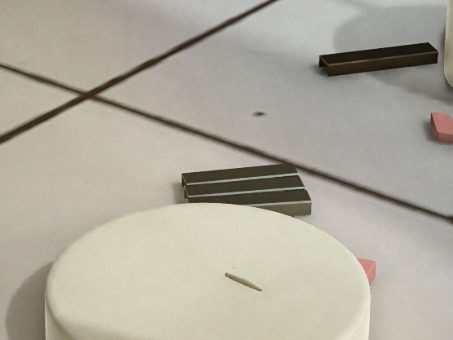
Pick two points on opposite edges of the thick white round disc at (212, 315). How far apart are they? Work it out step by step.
Real size ≈ 8.9 cm
Edges: (45, 315), (369, 315)
Size in the image = 369 − 45 = 324 px
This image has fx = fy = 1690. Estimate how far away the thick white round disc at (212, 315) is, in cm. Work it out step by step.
Depth = focal length × real size ÷ size in the image = 1690 × 8.9 ÷ 324 = 46.4 cm
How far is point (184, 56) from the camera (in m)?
0.659
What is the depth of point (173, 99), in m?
0.624
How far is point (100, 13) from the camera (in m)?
0.696
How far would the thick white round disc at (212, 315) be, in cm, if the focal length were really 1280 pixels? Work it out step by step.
Depth = focal length × real size ÷ size in the image = 1280 × 8.9 ÷ 324 = 35.2 cm
